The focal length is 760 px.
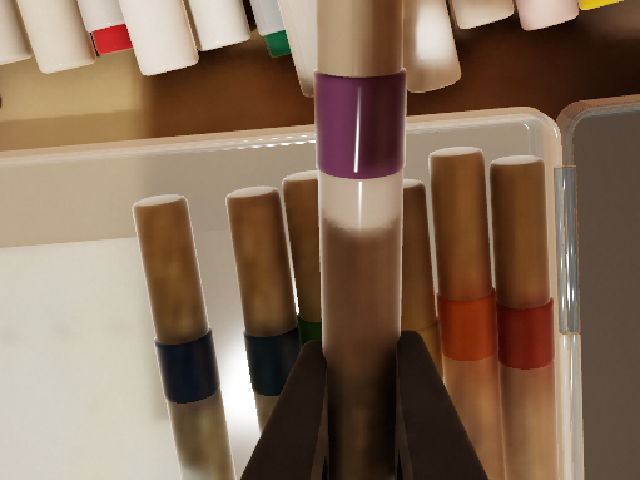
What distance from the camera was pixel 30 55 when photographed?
0.447ft

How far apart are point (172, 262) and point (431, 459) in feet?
0.239

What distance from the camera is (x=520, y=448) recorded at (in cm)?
14.3

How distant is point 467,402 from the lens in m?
0.140

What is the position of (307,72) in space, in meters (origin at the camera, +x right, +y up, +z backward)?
(-0.002, 0.026, -0.120)

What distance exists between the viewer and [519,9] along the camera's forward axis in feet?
0.414

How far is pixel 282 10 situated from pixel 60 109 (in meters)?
0.050

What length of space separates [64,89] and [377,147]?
0.079 meters

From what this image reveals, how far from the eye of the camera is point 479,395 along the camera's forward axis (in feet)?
0.458

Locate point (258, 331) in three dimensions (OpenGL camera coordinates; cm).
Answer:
(-1.1, -1.7, -14.0)

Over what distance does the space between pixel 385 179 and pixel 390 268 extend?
0.039 feet

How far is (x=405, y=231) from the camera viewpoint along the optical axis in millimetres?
132

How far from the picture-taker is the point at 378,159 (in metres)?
0.087

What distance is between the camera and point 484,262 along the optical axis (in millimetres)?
134

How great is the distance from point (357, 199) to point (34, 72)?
8.1cm

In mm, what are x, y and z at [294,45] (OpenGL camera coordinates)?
(-4, 30, -120)

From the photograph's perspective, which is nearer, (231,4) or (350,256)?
(350,256)

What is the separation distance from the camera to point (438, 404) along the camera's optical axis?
0.284ft

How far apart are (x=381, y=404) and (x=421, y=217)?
0.138 feet
